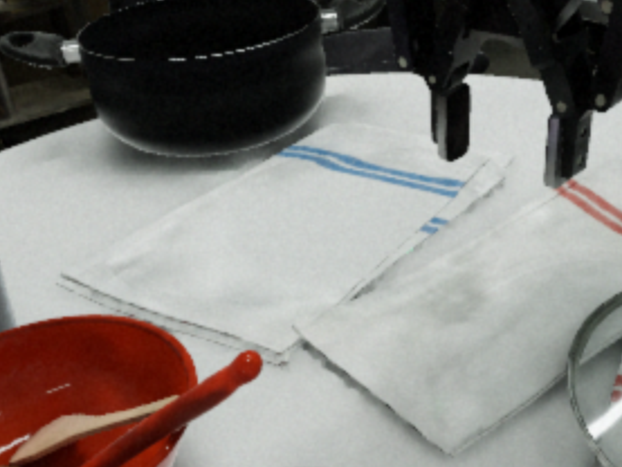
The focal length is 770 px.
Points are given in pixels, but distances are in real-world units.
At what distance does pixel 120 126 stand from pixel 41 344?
1.123 feet

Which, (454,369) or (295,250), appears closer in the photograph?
(454,369)

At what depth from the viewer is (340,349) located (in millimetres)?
484

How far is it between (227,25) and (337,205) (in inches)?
14.23

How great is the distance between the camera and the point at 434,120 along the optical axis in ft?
1.331

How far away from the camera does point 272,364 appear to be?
49.0 centimetres

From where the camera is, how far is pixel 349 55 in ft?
5.886

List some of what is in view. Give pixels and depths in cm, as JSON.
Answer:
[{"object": "black pot", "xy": [187, 99], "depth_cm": 71.4}, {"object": "white towel", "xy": [391, 187], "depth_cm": 66.9}, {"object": "red bowl", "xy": [19, 394], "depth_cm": 45.8}]

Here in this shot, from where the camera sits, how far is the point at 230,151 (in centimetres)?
76.0

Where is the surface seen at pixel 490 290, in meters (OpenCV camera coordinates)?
(0.123, 0.039, 0.520)

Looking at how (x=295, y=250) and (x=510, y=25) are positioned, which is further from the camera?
(x=295, y=250)

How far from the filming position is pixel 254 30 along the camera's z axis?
91.2 centimetres

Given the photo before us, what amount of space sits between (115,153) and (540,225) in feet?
1.431

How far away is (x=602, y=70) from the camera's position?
0.322 metres

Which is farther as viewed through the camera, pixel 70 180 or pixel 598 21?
pixel 598 21

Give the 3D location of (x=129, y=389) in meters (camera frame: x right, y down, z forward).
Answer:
(-0.104, 0.090, 0.456)

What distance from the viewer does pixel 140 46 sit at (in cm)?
89.4

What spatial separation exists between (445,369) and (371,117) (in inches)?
16.09
